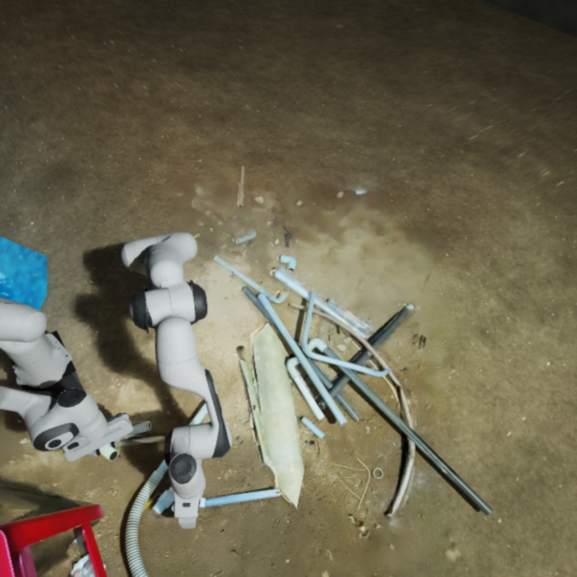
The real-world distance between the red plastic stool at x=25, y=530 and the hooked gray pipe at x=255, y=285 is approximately 113.8 centimeters.
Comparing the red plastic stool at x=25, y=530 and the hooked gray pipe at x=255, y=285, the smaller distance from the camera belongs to the red plastic stool.
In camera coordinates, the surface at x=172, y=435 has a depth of 113.8 centimeters.
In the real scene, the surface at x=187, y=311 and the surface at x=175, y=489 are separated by 46.7 centimeters, point to point.
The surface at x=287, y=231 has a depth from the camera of 201.4 centimeters.
